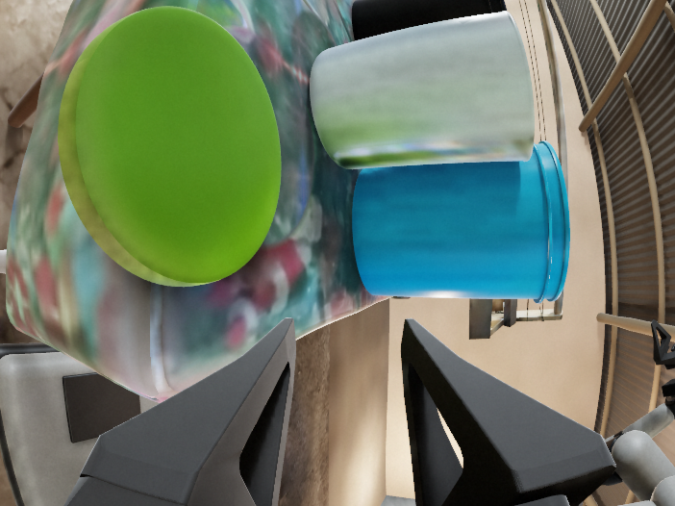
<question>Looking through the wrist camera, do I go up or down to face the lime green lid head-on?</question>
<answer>Up.</answer>
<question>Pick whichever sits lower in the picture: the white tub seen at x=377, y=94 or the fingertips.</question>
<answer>The fingertips.</answer>
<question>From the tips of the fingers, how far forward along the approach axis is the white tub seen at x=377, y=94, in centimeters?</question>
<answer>Approximately 18.3cm.</answer>
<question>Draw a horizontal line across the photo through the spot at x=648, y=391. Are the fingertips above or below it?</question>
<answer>Above.</answer>
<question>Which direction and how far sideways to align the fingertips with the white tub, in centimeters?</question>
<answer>2.3cm right.</answer>
